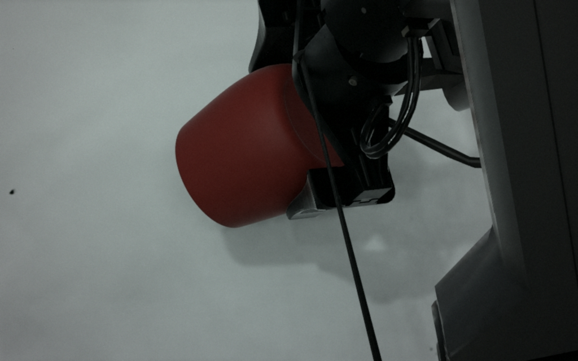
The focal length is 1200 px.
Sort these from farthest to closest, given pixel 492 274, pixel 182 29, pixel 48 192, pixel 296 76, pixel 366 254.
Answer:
pixel 182 29
pixel 48 192
pixel 366 254
pixel 296 76
pixel 492 274

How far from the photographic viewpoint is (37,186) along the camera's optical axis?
90.8cm

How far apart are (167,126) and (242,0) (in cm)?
13.1

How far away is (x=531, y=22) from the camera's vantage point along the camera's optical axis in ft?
1.087

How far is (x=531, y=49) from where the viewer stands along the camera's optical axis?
1.100 ft

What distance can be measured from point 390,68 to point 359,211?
0.193 m

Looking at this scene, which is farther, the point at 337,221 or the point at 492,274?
the point at 337,221

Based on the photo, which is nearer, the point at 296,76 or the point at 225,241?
the point at 296,76

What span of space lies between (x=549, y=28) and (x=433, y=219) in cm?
49.4

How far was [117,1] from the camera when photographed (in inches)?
39.27

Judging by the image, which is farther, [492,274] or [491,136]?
[492,274]

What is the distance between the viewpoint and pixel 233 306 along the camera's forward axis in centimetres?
81.6

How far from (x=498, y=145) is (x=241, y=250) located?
0.499m

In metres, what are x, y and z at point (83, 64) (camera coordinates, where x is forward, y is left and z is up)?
(0.967, 0.166, 0.094)

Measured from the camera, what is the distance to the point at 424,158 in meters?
0.849

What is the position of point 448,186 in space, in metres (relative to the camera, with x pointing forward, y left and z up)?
(0.833, -0.111, -0.004)

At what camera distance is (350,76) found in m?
0.659

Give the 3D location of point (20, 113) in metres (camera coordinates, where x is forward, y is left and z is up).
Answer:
(0.952, 0.214, 0.054)

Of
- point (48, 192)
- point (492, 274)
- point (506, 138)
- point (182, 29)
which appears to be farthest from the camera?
point (182, 29)

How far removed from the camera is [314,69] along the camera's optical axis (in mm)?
677

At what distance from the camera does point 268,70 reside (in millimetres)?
752

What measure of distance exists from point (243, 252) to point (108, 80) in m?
0.206

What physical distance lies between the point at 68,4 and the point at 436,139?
0.349m
